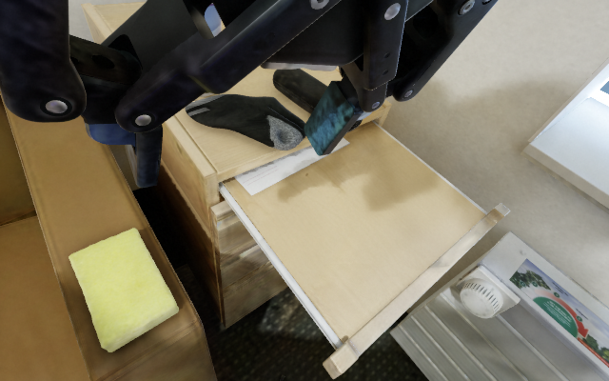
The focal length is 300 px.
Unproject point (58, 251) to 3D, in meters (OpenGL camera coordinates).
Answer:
(-0.280, -0.070, -0.343)

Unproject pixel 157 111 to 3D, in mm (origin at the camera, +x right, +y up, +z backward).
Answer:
(-41, 22, -83)

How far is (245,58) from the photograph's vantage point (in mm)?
75

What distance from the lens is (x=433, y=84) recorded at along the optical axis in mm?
614

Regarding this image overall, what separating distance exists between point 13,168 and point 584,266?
3.498ft

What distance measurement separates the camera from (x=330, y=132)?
159 mm

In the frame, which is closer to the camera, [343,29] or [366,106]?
[343,29]

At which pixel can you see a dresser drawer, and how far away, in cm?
(225, 266), 58.5 cm

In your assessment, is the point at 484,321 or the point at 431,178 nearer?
the point at 431,178

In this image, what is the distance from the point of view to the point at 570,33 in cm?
43.2

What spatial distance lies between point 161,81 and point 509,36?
1.952 ft

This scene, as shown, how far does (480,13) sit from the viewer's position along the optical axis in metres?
0.113

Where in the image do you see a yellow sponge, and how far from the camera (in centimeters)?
[121, 310], 29.4 centimeters

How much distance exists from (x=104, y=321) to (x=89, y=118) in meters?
0.280

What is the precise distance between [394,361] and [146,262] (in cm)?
93.4

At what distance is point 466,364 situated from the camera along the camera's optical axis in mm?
671

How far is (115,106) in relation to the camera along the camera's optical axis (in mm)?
80

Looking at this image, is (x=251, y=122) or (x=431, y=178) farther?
(x=431, y=178)

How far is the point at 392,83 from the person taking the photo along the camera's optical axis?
0.140 meters
